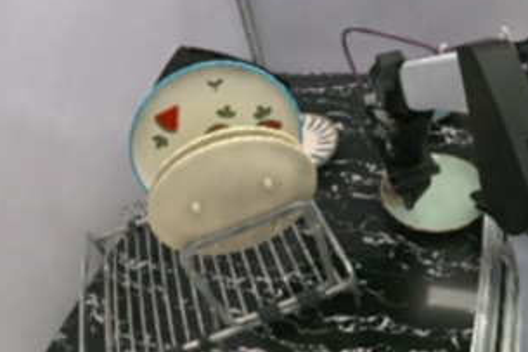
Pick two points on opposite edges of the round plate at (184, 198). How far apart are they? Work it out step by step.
Real size ≈ 16.7 cm
Edges: (147, 215), (307, 155)
Size in the image = √((307 − 147)² + (215 − 155)²) = 171 px
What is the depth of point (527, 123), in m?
0.211
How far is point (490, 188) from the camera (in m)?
0.251
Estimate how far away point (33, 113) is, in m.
0.555
